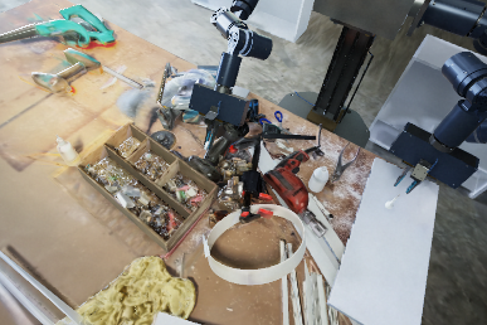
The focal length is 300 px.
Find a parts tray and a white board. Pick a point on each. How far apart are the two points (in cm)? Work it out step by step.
Parts tray: at (127, 165), depth ≈ 92.0 cm
White board: at (394, 280), depth ≈ 74.1 cm
Gap in the image plane ≈ 77.3 cm
Depth gap = 92.0 − 74.1 = 17.9 cm
Distance = √(gap in the image plane² + depth gap²) = √(77.3² + 17.9²) = 79.3 cm
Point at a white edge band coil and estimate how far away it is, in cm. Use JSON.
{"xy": [298, 255], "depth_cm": 72.1}
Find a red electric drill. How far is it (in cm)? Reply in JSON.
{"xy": [291, 185], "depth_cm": 90.8}
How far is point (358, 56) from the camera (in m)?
1.378
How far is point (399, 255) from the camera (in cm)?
78.3
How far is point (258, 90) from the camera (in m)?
2.429
